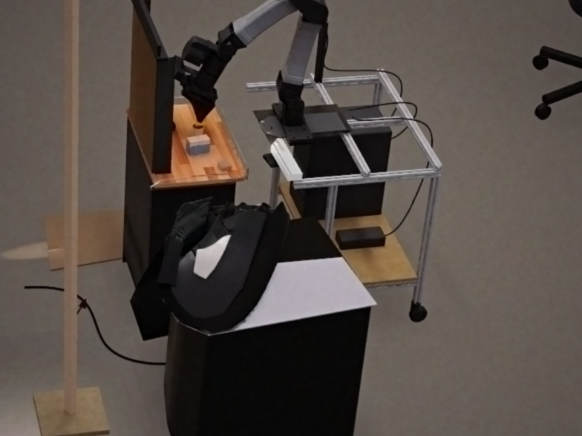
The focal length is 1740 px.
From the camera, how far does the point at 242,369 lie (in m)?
4.35

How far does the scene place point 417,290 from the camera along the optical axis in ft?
16.63

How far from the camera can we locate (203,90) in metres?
4.78

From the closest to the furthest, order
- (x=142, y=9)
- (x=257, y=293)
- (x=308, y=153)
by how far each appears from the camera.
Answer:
1. (x=257, y=293)
2. (x=142, y=9)
3. (x=308, y=153)

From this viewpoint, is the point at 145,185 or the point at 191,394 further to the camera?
the point at 145,185

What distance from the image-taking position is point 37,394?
15.456 feet

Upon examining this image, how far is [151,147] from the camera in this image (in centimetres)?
467.6

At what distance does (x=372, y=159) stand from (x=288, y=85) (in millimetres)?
479

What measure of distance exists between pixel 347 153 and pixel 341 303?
84.9cm

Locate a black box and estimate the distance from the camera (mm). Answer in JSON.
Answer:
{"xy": [241, 380], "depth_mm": 4369}

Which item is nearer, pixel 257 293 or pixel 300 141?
pixel 257 293

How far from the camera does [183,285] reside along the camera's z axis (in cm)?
433.5

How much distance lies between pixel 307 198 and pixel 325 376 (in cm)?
84.3

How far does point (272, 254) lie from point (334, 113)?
0.65m

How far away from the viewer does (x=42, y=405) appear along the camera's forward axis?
4.68 metres

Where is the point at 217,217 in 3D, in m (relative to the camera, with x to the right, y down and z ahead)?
(-0.193, -0.001, 4.535)

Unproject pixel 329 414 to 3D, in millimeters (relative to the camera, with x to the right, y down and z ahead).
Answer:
(100, 518, 4561)

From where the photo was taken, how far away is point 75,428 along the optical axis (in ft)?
15.13
